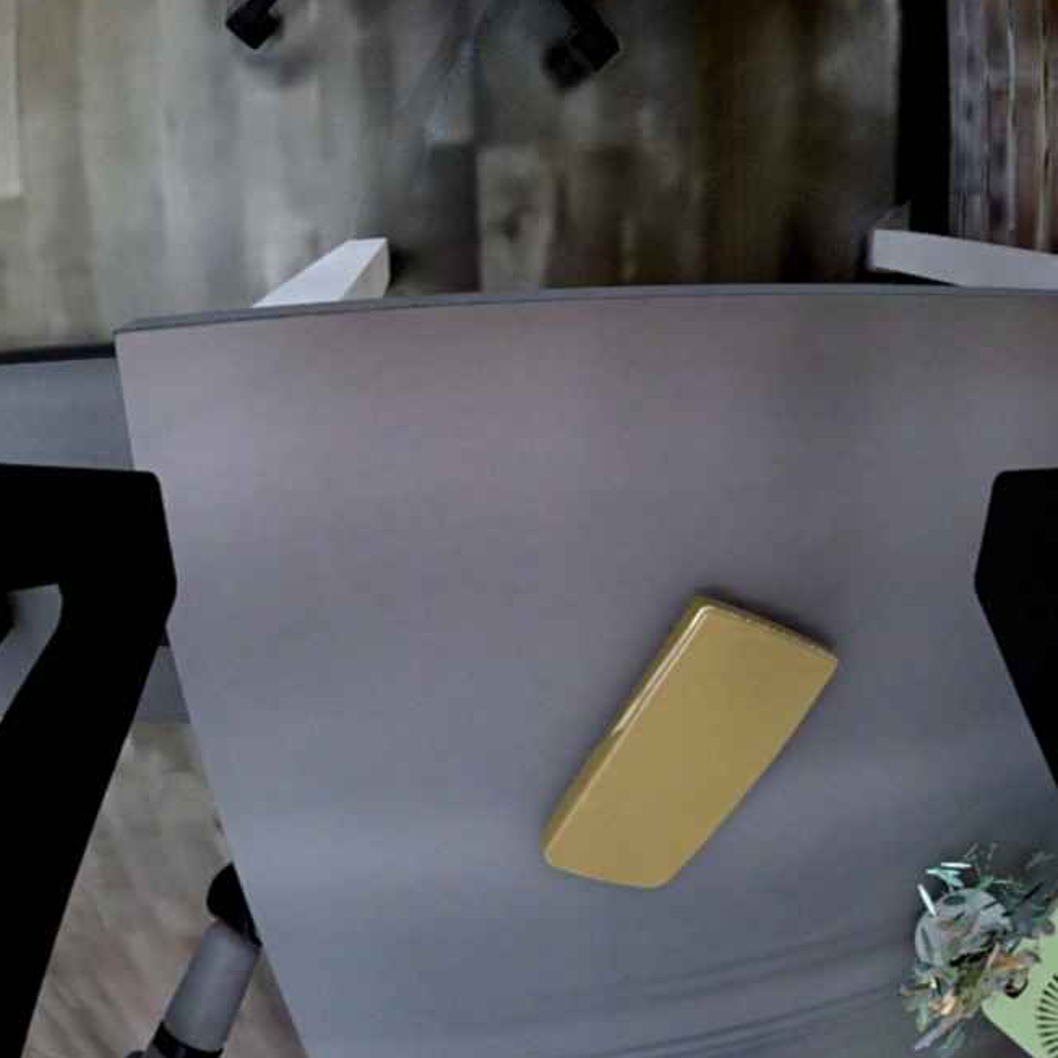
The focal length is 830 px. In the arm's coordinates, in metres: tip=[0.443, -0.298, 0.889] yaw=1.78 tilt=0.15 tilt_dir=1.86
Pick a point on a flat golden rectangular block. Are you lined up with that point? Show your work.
Flat golden rectangular block: pixel (648, 682)
Where the gripper would land: (428, 218)
Gap right in the picture ≈ 0.072 m
Gap up in the picture ≈ -0.161 m
Picture right, in the arm's axes = (cos(yaw), sin(yaw)) = (cos(1.78), sin(1.78)) = (-0.208, 0.978)
Picture up, in the arm's axes = (-sin(yaw), cos(yaw)) = (-0.978, -0.208)
Move = gap right · picture right + gap up · picture up = 0.072 · (-0.208, 0.978) + (-0.161) · (-0.978, -0.208) = (0.142, 0.104) m
Target = tip + move = (0.443, -0.298) + (0.142, 0.104) = (0.585, -0.194) m
Length of the move = √(0.142² + 0.104²) = 0.176 m
Lined up (within 0.02 m)? 0.176 ≥ 0.02, so no
